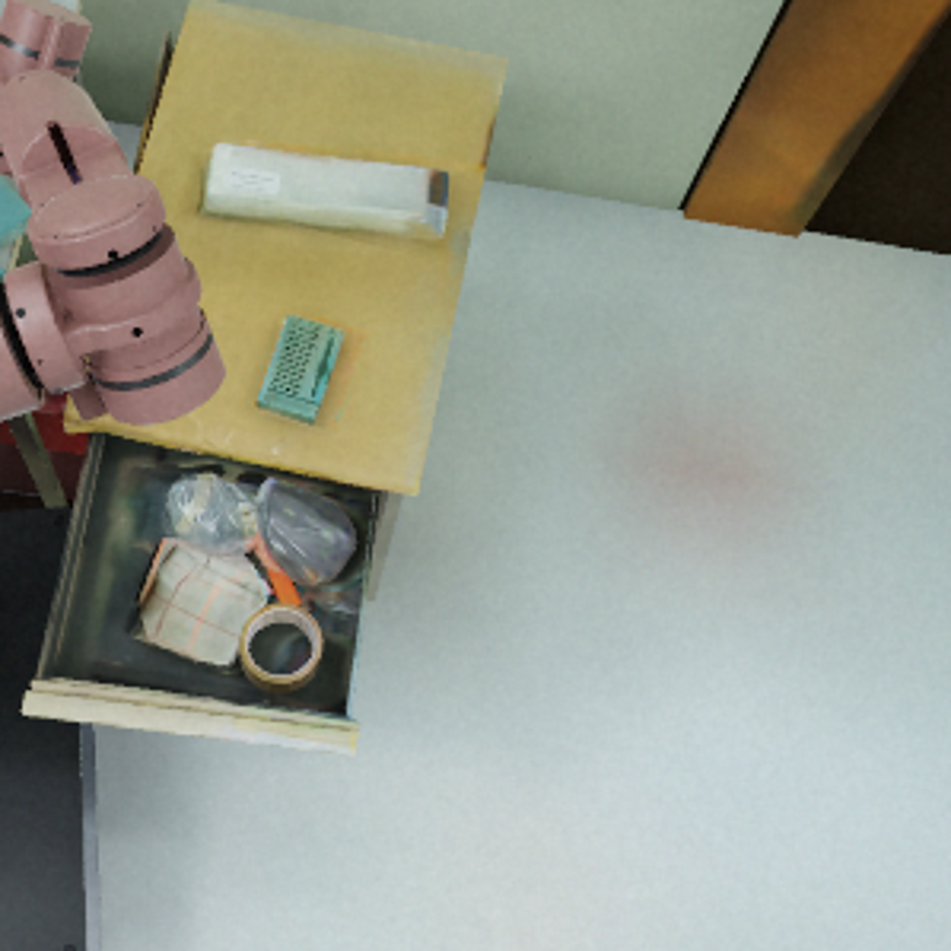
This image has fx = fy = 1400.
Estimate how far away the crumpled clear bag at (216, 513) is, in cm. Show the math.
Actual size: about 11.0 cm
Edges: (168, 498), (256, 527)
Size in pixels = sqrt((256 - 168)^2 + (527 - 498)^2) = 93 px
Distance = focal length * actual size / size in pixels = 1400 * 11.0 / 93 = 165.6 cm
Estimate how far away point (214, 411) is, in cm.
158.4
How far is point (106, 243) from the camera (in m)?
0.837
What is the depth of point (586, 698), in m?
2.147
